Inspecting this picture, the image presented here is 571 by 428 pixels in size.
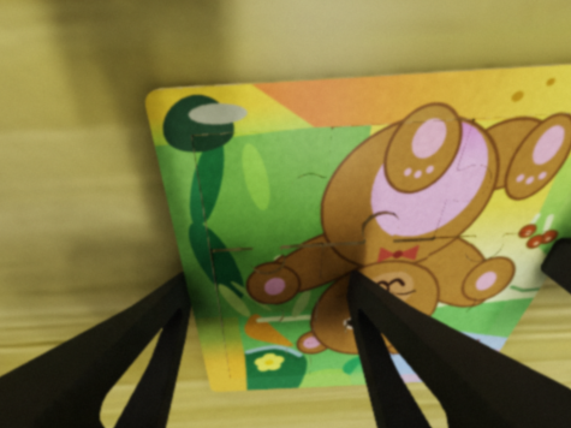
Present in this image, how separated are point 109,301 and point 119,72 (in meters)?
0.09

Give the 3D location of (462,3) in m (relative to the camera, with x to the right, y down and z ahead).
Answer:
(0.044, -0.054, 0.079)

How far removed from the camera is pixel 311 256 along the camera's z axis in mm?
107

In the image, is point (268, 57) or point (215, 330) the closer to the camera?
point (268, 57)

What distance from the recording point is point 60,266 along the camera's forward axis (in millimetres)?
101

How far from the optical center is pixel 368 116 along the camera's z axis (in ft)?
0.28

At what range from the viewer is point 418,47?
83mm

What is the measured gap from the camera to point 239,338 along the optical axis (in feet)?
0.41

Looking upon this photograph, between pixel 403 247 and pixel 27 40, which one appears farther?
pixel 403 247

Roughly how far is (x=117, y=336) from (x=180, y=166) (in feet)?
0.16

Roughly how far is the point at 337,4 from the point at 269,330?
11.9 centimetres

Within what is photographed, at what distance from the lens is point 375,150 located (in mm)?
90

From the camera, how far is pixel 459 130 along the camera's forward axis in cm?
9.0

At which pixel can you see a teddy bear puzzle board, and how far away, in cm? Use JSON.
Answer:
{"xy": [457, 89], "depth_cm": 8.5}

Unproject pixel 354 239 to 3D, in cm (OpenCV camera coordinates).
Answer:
(2.4, 1.0, 10.6)

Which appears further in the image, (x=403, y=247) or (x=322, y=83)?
(x=403, y=247)

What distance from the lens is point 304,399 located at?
16.9cm

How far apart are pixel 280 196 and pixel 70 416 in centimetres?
7.4
